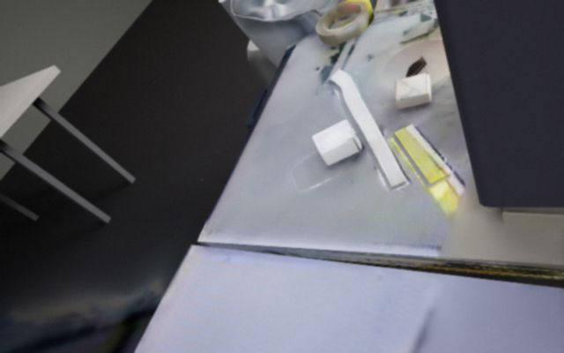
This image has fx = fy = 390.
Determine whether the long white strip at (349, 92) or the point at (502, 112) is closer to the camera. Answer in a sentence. The nearer one is the point at (502, 112).
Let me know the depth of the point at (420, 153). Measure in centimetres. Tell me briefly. Roughly 48.9cm from the viewpoint.
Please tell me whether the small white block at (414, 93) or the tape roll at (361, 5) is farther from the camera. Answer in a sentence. That would be the tape roll.
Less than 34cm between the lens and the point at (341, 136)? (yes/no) no
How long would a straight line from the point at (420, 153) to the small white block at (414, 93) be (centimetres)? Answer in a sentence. My estimate is 10.1cm.
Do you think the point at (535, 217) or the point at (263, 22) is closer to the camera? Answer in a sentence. The point at (535, 217) is the nearer one.
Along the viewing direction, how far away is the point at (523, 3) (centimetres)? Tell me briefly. 21.8cm or so.
